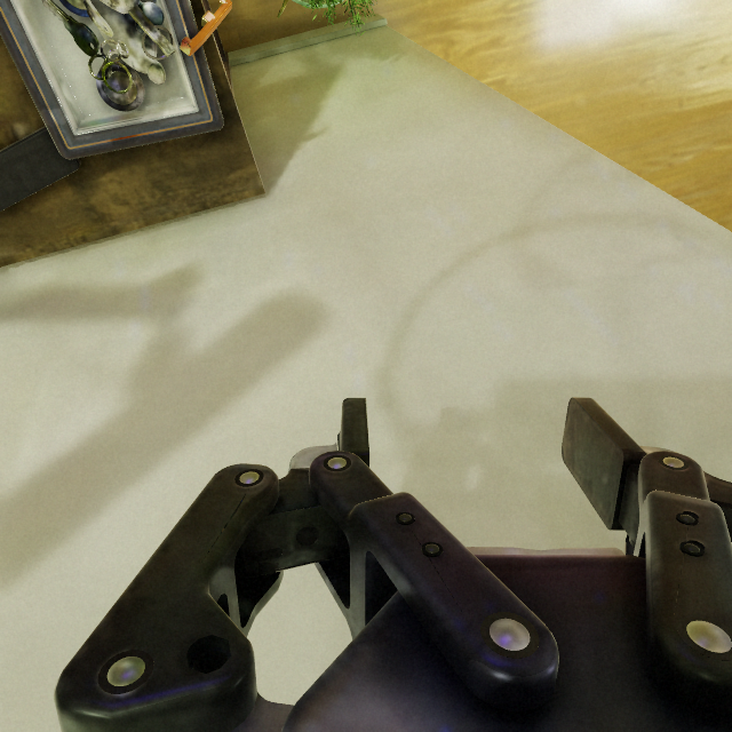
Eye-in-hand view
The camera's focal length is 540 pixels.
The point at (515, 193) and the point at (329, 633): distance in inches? Around 15 in.
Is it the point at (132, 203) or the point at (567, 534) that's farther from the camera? The point at (132, 203).
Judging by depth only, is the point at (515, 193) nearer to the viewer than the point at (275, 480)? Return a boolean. False
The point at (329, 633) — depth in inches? Around 9 in.
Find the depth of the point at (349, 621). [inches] Around 4 in.
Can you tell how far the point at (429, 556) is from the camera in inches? Around 3 in.
